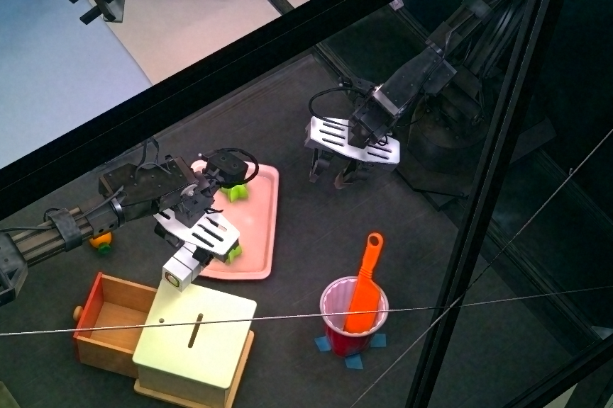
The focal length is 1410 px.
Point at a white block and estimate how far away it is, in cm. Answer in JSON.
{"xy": [182, 251], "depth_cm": 204.1}
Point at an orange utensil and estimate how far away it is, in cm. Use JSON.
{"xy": [360, 302], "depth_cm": 215.2}
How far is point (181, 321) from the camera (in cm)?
210.0
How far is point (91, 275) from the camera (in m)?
2.26
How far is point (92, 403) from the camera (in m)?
2.14
